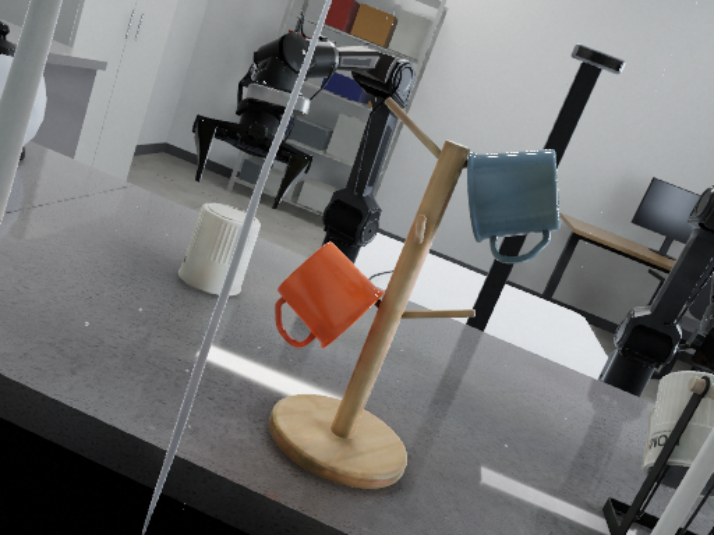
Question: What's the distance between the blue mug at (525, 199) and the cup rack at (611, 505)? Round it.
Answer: ~35 cm

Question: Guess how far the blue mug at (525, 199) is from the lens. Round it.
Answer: ~53 cm

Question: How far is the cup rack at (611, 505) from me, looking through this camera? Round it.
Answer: ~69 cm

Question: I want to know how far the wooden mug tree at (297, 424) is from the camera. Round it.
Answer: ~62 cm

